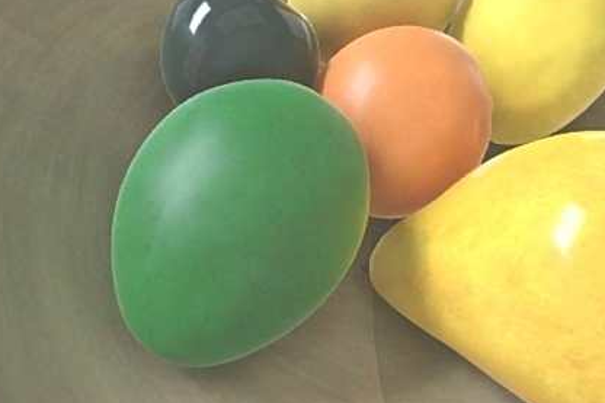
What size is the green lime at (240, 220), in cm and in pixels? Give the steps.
Real size ≈ 6.5 cm
Opposite edges: (240, 81), (240, 357)
Size in pixels = 357 − 81 = 276 px
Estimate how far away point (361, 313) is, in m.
0.117
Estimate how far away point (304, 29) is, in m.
0.116
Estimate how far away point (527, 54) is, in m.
0.119
